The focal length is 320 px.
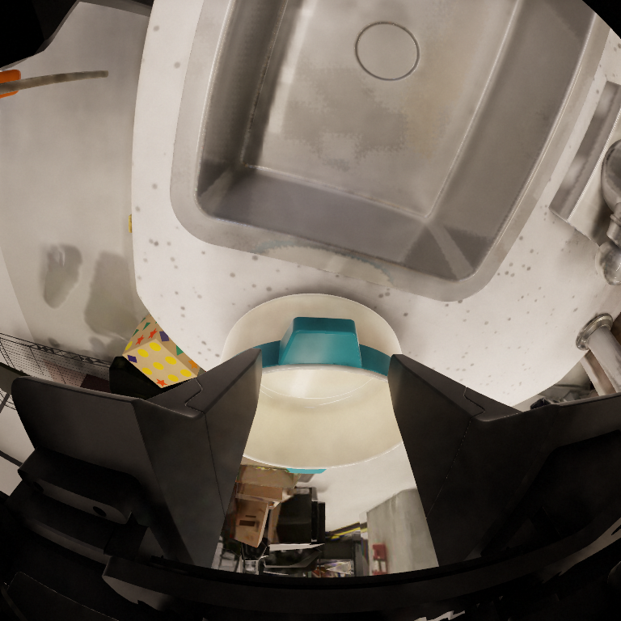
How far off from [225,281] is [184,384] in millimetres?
114

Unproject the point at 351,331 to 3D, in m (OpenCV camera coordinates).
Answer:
(0.016, 0.008, 0.123)

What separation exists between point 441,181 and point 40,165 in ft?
3.294

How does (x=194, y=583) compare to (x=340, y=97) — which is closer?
(x=194, y=583)

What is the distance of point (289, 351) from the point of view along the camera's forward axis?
0.421 feet

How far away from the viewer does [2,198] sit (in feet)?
2.093

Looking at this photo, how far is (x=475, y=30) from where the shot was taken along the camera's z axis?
123mm

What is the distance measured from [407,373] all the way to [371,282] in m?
0.092

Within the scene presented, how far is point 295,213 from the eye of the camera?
0.557 ft

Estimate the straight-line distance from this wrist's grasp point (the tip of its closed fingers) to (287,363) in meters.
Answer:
0.027

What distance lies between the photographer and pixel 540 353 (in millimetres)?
219

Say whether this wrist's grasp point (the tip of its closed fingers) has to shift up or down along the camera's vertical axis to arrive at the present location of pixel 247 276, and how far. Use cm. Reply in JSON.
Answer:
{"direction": "up", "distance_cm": 3.9}

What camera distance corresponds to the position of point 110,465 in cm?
3.9

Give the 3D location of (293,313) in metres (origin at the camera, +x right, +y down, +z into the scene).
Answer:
(-0.009, 0.001, 0.161)

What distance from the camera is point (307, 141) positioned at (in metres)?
0.183

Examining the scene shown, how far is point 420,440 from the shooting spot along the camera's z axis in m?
0.080

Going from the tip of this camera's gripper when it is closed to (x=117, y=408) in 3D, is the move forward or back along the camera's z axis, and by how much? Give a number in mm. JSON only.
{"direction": "back", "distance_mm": 76}

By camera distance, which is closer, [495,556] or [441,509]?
[495,556]

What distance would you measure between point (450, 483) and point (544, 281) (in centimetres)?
17.6

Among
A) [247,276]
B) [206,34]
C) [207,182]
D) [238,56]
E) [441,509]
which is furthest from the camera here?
[247,276]

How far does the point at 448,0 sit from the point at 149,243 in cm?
23.8

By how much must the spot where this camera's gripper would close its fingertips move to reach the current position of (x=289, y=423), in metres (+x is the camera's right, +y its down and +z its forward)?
(-0.022, 0.068, 0.125)

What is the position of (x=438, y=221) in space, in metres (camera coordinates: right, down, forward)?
(0.090, -0.062, 0.204)

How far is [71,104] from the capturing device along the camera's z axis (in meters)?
0.507

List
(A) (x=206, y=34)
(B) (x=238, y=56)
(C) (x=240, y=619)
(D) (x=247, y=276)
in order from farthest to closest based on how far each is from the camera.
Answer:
(D) (x=247, y=276) → (B) (x=238, y=56) → (A) (x=206, y=34) → (C) (x=240, y=619)

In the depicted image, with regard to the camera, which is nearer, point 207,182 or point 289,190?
point 207,182
